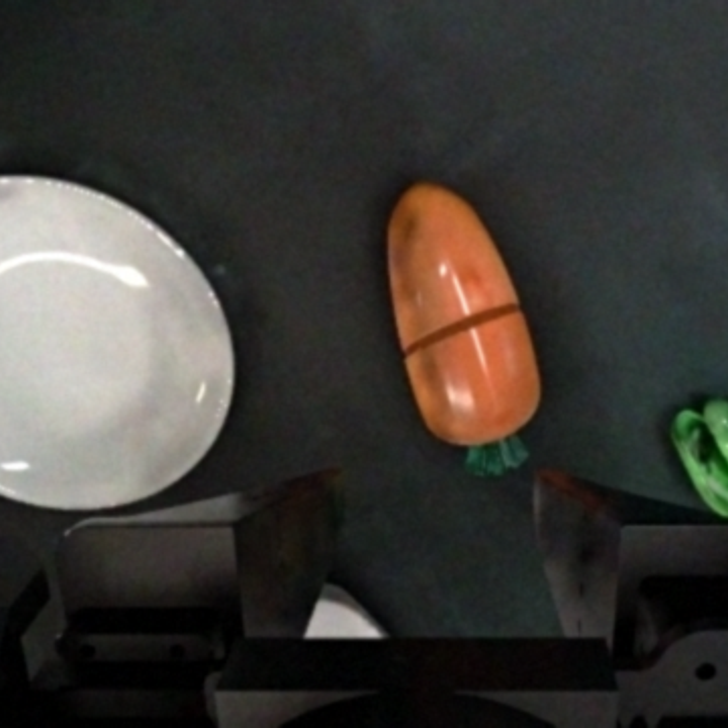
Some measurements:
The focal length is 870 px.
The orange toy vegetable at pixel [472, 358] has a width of 3.3 cm.
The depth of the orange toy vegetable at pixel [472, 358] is 22.2 cm.
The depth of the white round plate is 25.6 cm.
